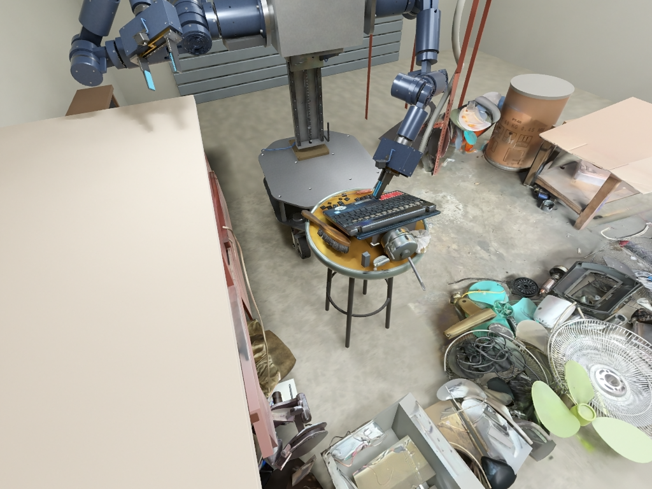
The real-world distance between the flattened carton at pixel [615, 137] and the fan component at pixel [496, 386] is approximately 1.38 m.
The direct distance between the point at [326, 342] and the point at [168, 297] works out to 0.93 m.
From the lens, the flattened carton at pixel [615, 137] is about 1.58 m away.
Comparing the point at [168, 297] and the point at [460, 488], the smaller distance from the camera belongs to the point at [168, 297].
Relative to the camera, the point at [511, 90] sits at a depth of 1.91 m.
